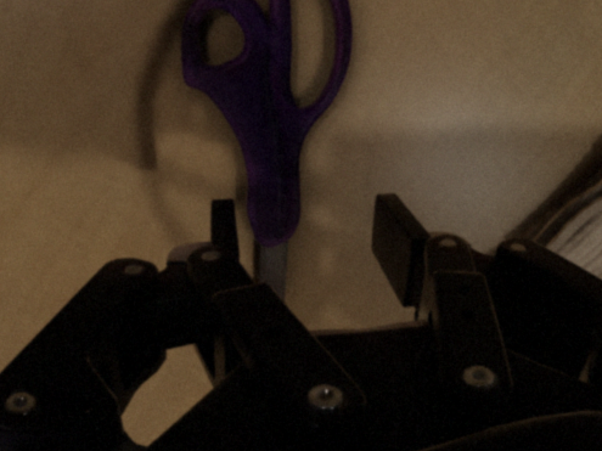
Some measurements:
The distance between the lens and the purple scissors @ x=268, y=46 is 18.7 cm.
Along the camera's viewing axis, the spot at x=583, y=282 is 11.2 cm out.
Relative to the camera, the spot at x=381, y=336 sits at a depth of 10.1 cm.
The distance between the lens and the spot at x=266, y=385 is 8.2 cm.
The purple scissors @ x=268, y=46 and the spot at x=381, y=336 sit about 12.7 cm from each other.
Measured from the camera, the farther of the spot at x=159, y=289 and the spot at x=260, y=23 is the spot at x=260, y=23.
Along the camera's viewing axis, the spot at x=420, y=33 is 20.4 cm out.
